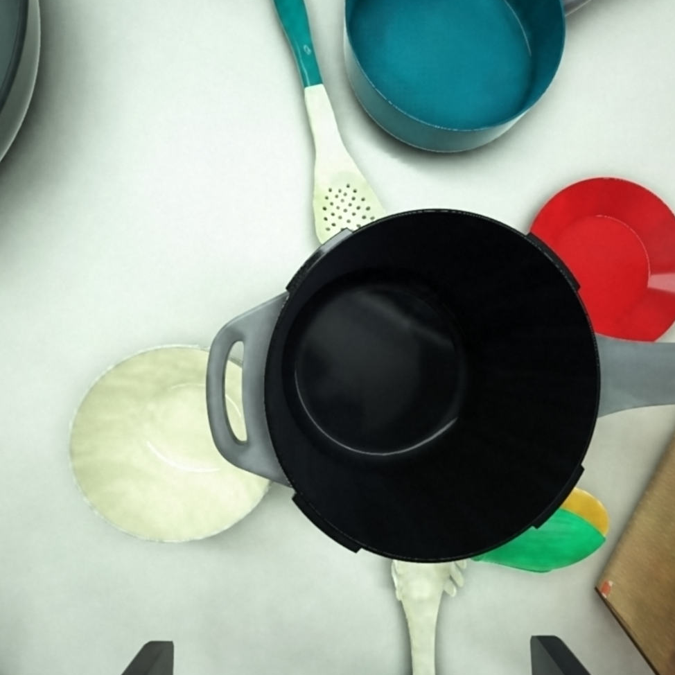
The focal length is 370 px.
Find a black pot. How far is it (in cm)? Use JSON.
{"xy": [440, 384], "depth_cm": 20.4}
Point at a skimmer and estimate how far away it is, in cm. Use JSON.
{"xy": [335, 168], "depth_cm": 19.9}
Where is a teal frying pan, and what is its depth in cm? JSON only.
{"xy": [486, 44], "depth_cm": 21.1}
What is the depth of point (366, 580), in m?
0.203
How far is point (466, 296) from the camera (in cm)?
18.5
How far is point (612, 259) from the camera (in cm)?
21.5
